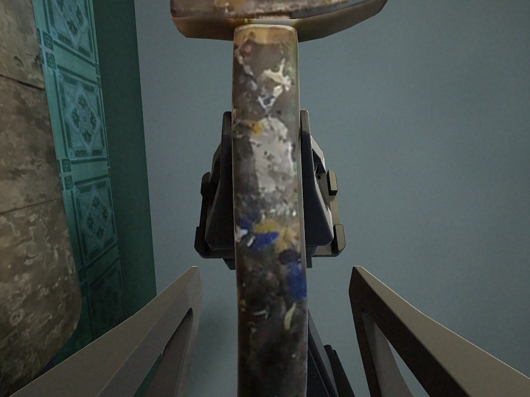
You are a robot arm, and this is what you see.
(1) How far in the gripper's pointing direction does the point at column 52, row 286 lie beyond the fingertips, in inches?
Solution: Around 3.8 in to go.
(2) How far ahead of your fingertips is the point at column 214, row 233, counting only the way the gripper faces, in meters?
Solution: Something like 0.052 m.
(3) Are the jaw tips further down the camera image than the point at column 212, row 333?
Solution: No.
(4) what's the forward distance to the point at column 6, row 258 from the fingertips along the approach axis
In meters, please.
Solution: About 0.071 m, forward only.
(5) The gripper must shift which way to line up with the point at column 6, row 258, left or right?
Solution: My answer: left.
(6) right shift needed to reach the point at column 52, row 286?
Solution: No.
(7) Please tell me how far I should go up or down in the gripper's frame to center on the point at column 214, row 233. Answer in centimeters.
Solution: The gripper should go 1.7 cm down.
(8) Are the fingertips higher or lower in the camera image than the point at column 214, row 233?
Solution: In the camera image, the fingertips appear lower than the point at column 214, row 233.
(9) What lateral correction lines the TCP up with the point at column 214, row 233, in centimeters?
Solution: 3.4 cm to the left or so.
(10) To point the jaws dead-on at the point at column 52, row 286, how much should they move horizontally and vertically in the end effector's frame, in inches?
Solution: The gripper should go 7.6 in to the left and 4.3 in down.
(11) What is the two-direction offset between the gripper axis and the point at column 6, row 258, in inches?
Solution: The sideways and vertical offset from the gripper's axis to the point at column 6, row 258 is 7.4 in to the left and 2.2 in down.
